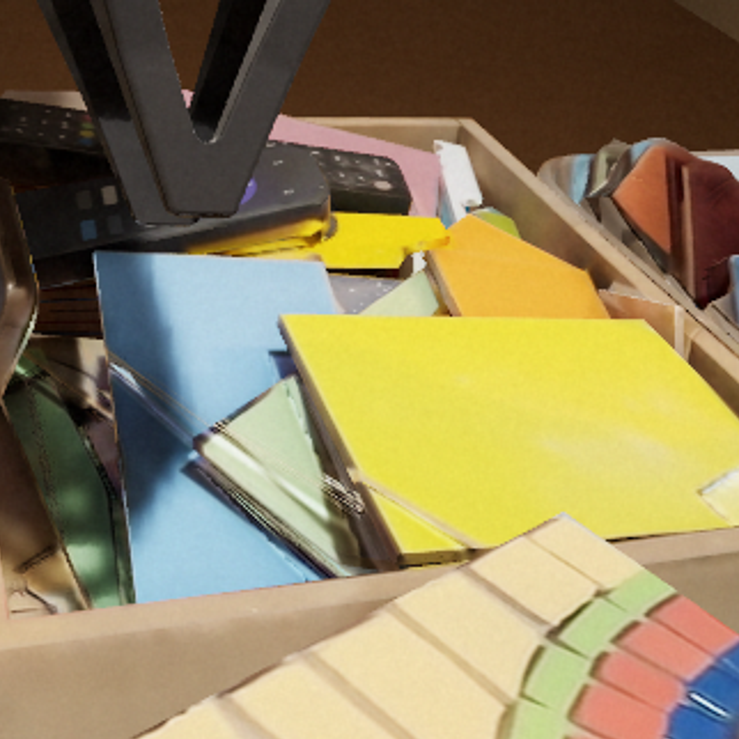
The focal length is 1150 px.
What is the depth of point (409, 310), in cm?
43.5
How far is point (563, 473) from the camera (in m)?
0.356
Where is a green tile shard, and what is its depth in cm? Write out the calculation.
Pixel: (51, 469)
Opposite edges: (39, 494), (98, 469)
Size in pixels = sqrt((98 - 39)**2 + (494 - 469)**2) = 64 px
Real size ~ 2.2 cm
Depth = focal length * real size / size in pixels = 1150 * 2.2 / 64 = 39.5 cm
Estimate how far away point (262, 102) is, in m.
0.235
